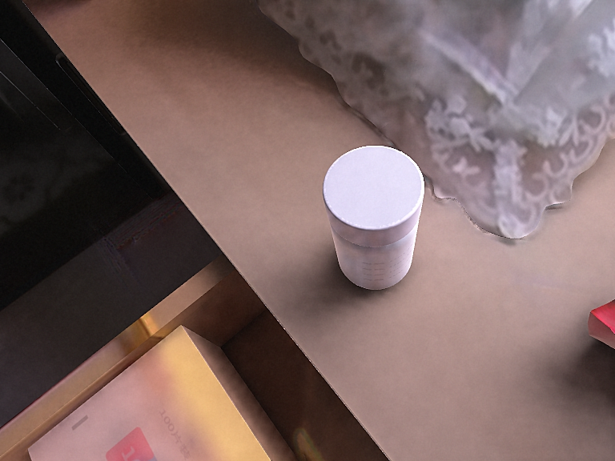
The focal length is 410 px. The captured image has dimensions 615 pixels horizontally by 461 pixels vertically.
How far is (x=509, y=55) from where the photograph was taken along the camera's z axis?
245 millimetres

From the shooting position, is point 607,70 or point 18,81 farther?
point 18,81

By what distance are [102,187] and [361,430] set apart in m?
1.523

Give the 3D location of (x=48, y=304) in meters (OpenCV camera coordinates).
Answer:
(-0.866, 0.248, 1.362)

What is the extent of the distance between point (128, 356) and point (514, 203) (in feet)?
0.911

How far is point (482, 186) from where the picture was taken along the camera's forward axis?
0.261 metres

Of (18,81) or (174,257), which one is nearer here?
(174,257)

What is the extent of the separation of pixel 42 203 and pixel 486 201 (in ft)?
5.724

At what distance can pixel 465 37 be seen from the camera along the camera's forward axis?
0.249m

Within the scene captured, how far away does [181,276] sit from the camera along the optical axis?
1331mm

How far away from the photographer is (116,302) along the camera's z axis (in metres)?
1.324

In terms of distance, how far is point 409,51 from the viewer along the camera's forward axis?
0.920ft

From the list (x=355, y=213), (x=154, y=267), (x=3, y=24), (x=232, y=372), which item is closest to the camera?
(x=355, y=213)

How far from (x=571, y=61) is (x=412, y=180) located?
15.1cm

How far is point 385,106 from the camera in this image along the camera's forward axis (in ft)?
0.963

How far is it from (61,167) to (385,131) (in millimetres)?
1723

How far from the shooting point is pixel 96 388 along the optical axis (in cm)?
28.8

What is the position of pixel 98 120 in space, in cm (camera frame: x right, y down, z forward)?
(-59.6, -31.3, 115.9)

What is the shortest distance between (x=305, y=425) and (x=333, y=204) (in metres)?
0.232

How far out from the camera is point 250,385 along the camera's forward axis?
35.9 cm

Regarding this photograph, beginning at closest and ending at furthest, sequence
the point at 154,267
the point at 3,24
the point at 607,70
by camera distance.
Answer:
the point at 607,70, the point at 3,24, the point at 154,267

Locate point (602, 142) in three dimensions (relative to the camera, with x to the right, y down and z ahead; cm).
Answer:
(18.3, -5.4, 25.2)

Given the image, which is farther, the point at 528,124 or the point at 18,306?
the point at 18,306
